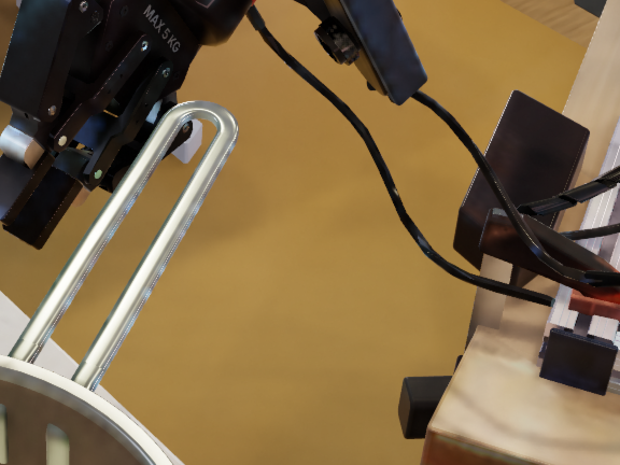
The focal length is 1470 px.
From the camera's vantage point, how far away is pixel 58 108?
2.091 ft

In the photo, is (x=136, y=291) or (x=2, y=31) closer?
(x=136, y=291)

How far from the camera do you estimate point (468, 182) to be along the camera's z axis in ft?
7.363

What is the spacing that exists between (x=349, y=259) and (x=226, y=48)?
572mm

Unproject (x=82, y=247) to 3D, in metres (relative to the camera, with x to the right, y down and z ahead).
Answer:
(-0.071, 0.005, 0.458)

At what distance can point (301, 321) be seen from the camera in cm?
196.3

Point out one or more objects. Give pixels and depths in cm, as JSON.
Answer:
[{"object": "steel saucepan", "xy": [14, 448], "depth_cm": 43.0}]

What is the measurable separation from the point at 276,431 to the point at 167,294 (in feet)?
0.925

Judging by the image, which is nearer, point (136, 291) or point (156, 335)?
point (136, 291)

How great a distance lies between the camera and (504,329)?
0.861 meters

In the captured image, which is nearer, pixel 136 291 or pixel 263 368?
pixel 136 291

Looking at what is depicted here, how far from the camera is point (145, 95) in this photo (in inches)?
26.73

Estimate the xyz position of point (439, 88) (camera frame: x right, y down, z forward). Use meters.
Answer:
(0.216, -0.239, 2.444)

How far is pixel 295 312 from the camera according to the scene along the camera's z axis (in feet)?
6.480

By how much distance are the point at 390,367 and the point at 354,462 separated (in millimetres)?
176

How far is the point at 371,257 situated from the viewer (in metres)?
2.081

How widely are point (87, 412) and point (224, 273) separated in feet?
5.315

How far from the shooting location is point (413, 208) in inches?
85.85
